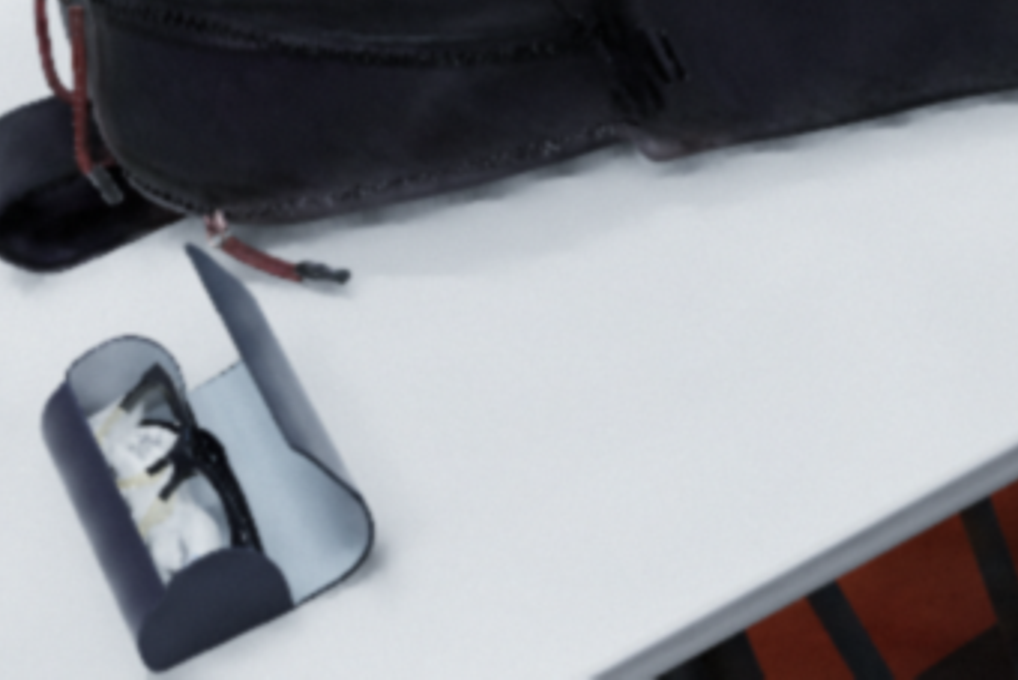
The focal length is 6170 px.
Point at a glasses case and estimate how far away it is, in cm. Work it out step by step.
Pixel: (205, 606)
Endpoints: (77, 514), (304, 392)
Span in the image = sqrt((304 - 77)**2 + (514 - 392)**2) = 258 px
Real span ~ 9.6 cm
Depth = focal length * real span / span in the image = 6170 * 9.6 / 258 = 229.6 cm
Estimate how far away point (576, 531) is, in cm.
210.3
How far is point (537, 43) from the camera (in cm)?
226.0
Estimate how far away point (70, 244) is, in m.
2.400
